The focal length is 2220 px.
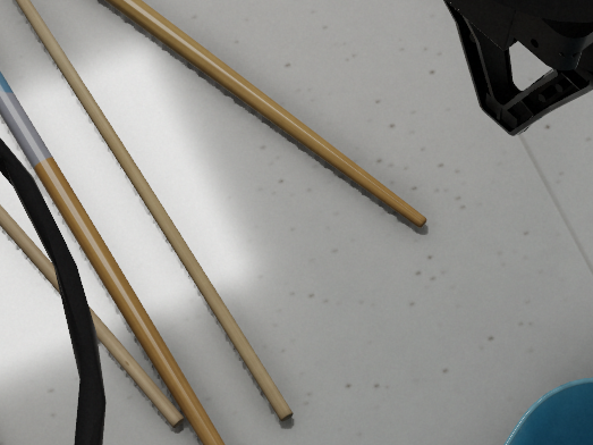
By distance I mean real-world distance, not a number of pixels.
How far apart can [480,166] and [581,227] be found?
0.131ft

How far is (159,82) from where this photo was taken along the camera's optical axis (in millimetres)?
755

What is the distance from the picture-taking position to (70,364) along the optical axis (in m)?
0.71

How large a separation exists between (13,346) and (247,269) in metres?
0.08

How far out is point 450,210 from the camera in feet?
2.44

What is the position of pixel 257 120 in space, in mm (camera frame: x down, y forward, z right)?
(-34, 752, -13)

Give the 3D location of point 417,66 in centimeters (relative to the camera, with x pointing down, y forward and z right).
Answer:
(-5.4, 76.3, 4.2)

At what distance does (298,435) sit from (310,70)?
13.1cm

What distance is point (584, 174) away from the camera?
2.462ft

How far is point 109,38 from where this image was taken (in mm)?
761

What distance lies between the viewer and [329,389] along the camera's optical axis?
715 mm

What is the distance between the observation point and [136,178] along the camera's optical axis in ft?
2.41

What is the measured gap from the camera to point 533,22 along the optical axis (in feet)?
1.69

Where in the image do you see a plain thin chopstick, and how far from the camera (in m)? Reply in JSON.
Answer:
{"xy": [175, 241], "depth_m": 0.727}
